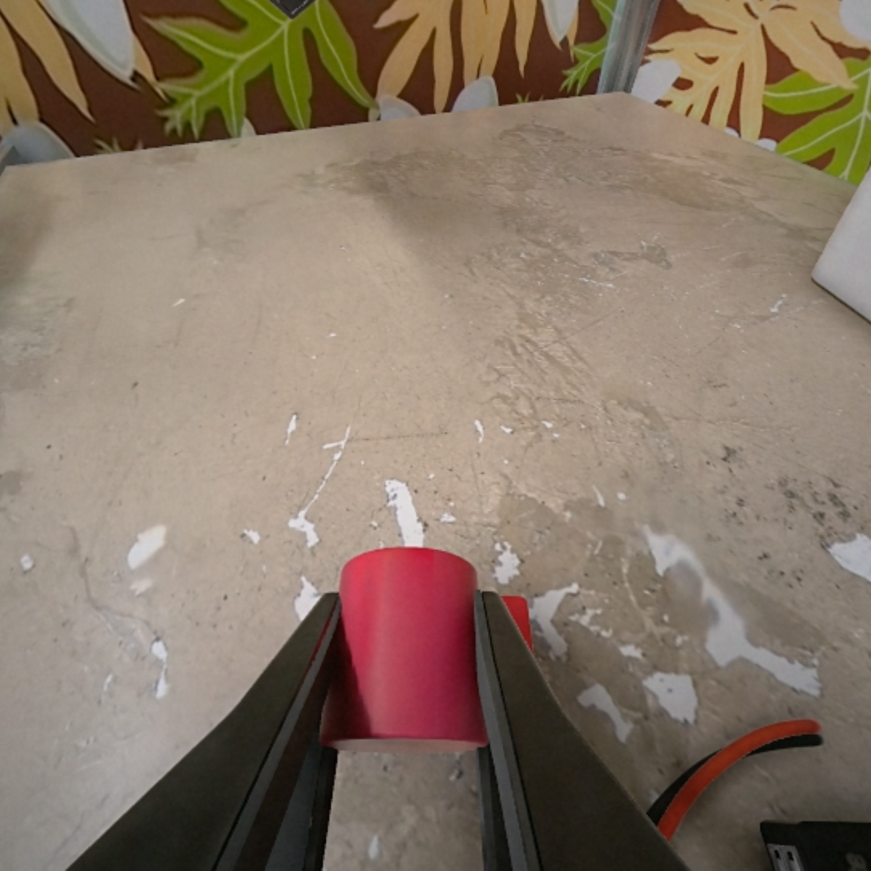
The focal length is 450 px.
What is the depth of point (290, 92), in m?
0.51
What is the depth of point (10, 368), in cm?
23.8
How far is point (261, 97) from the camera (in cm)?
50.2
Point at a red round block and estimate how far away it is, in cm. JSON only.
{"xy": [412, 682], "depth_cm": 7.3}
